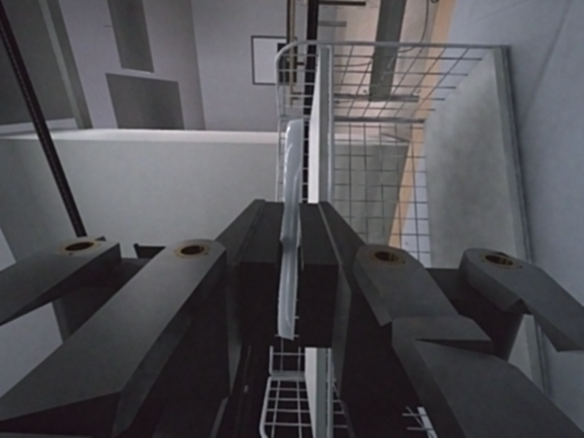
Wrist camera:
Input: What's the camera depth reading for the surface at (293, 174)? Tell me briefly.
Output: The camera is 10.6 centimetres from the surface at (293, 174).
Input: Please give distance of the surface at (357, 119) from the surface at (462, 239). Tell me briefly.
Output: 23.7 centimetres or so.
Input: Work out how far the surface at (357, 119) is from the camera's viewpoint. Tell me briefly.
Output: Estimated at 43.1 centimetres.
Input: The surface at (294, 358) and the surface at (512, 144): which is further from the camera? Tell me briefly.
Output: The surface at (294, 358), I'd say.
